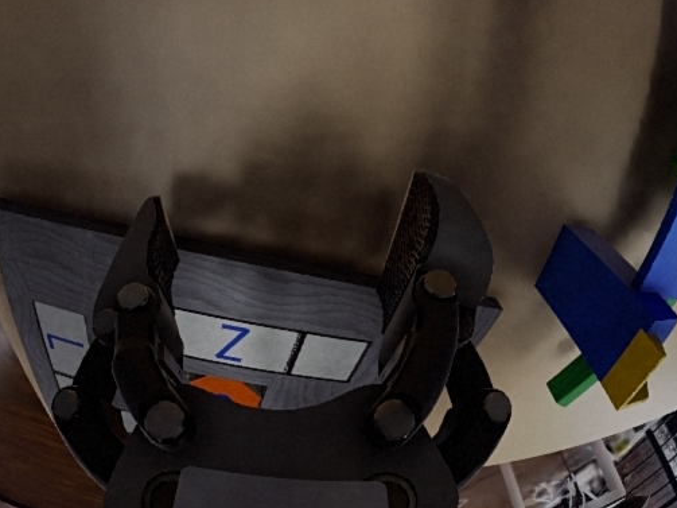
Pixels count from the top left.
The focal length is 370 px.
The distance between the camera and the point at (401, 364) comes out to 3.0 inches.
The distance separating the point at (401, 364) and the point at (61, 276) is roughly 5.4 inches.
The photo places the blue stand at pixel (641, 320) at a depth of 4.0 inches.
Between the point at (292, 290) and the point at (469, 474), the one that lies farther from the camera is the point at (292, 290).
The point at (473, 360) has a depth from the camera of 3.6 inches.
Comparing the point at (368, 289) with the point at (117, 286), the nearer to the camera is the point at (117, 286).
